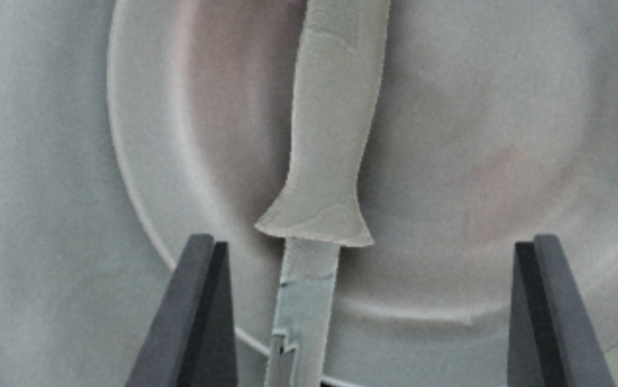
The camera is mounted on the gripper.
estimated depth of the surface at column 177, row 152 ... 14.7 in.
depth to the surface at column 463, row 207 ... 15.2 in.
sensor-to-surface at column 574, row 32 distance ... 15.0 in.
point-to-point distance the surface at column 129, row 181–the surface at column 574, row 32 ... 6.5 in.
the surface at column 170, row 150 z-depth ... 14.6 in.
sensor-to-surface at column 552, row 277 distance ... 6.5 in.
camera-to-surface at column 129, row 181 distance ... 14.5 in.
